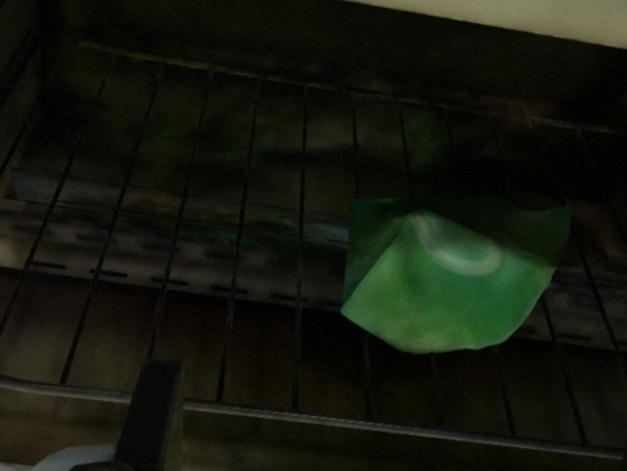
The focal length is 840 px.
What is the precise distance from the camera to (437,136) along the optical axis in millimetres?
385

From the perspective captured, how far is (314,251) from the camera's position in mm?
304

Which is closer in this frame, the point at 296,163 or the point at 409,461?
the point at 409,461

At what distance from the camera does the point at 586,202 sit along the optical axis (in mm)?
406

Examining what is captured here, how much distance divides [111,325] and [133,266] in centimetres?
2.2

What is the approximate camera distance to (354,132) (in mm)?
332

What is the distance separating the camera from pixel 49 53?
0.361 metres

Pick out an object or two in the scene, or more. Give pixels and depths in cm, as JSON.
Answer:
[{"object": "oven rack", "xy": [322, 419], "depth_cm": 22.0}]

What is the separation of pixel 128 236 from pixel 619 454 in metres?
0.169

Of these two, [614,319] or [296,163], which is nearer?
[614,319]

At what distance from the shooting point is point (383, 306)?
0.242m

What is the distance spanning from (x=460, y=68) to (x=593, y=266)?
0.365ft

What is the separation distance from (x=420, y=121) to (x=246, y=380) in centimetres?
15.8

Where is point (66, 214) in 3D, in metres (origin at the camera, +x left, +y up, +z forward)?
(0.088, 0.007, 0.295)

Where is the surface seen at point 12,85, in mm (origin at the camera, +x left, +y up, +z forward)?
(113, 56, 313)

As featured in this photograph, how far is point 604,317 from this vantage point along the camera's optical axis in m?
0.272

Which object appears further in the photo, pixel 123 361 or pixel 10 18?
pixel 10 18

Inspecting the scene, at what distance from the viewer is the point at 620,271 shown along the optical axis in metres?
0.331
